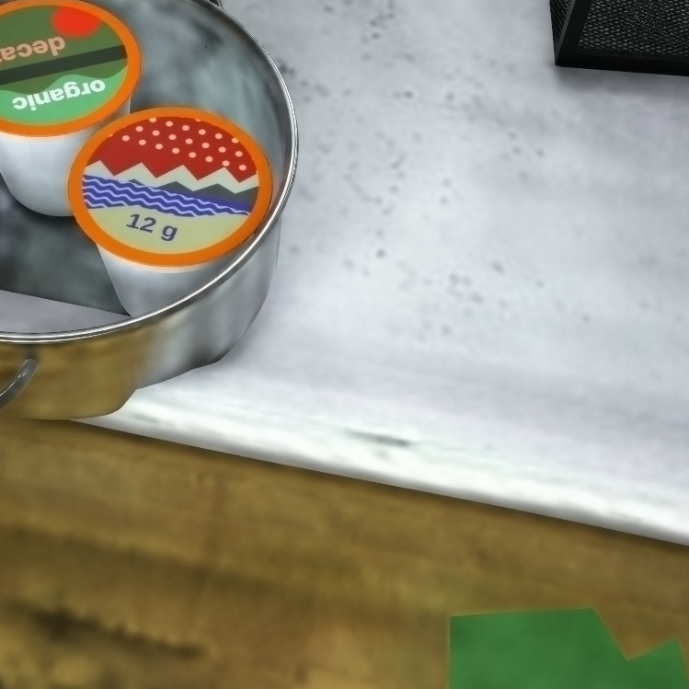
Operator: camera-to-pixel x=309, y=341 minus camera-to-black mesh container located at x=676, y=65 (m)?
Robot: -0.061 metres.
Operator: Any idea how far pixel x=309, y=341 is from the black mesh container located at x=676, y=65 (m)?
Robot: 0.164 metres.
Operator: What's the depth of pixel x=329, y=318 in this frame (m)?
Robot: 0.309 metres.
